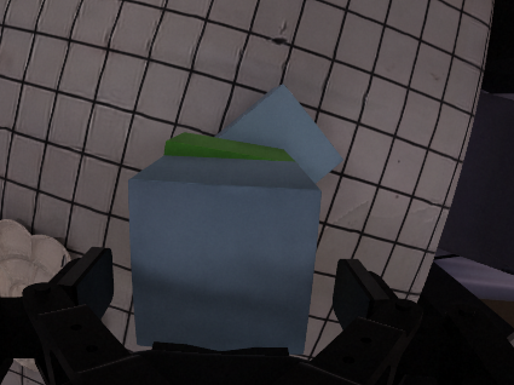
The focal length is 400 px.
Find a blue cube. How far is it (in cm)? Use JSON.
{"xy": [197, 239], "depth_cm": 14.3}
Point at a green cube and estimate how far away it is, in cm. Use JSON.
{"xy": [173, 145], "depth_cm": 20.6}
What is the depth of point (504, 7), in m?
0.469
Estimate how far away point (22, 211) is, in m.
0.348
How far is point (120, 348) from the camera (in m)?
0.070
